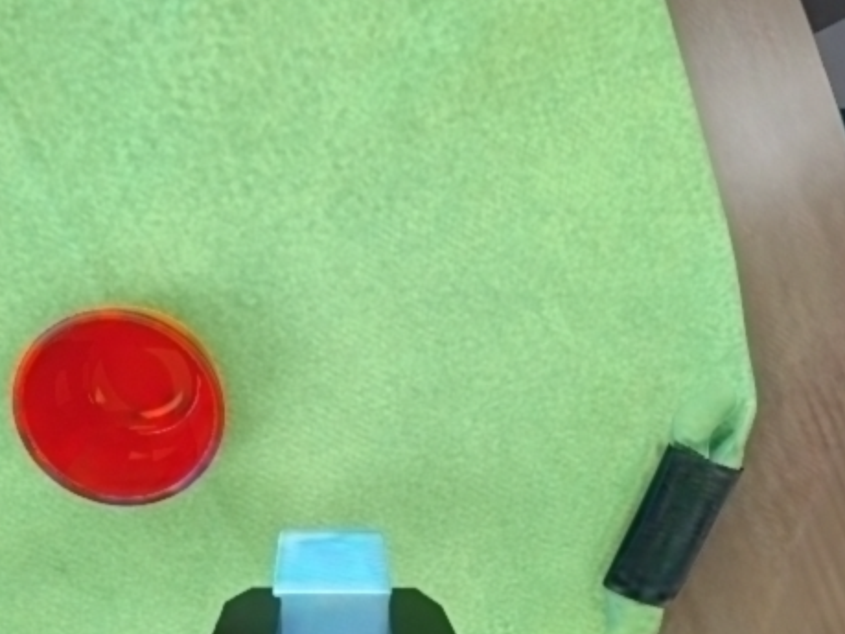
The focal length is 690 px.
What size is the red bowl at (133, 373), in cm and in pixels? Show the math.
Real size: about 4.7 cm
Edges: (12, 406), (224, 406)
Apparent size = 224 - 12 = 212 px
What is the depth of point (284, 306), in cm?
17.6
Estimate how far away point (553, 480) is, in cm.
19.2
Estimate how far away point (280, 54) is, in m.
0.16
